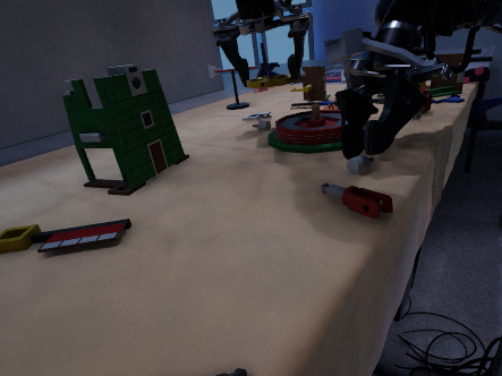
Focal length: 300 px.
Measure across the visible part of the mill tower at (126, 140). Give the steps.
Physical size: about 13.9 cm
Edges: (108, 77), (141, 187)
Size in pixels = sqrt((141 - 108)^2 + (187 - 77)^2) = 115 px
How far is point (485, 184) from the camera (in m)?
1.770
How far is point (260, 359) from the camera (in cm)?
16.6
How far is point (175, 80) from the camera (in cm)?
109.2
